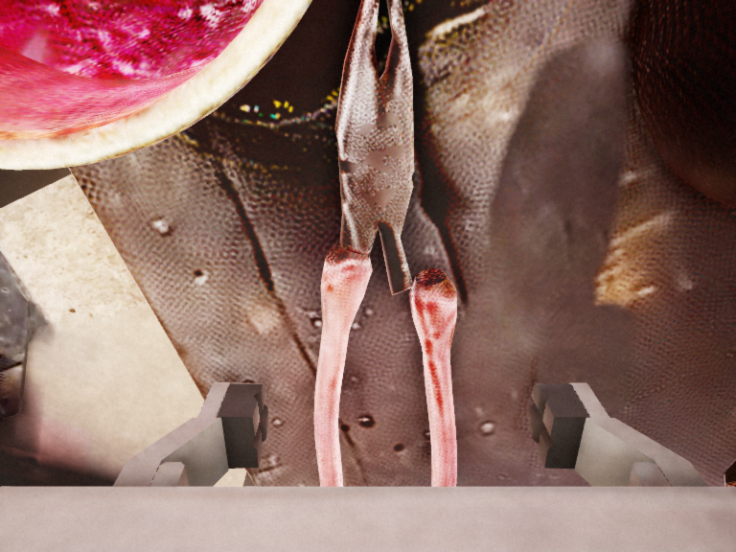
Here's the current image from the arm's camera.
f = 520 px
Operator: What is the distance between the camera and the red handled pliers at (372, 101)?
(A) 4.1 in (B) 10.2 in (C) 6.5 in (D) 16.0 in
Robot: C
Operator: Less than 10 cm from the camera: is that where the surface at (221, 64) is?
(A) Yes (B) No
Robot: A
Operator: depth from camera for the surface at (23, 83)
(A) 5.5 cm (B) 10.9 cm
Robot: B
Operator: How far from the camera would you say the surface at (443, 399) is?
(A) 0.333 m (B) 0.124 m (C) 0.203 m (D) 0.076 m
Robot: C
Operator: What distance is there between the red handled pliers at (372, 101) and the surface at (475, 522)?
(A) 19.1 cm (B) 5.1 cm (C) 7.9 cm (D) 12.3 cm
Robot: D
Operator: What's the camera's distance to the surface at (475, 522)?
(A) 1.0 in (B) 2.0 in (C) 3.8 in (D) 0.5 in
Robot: C
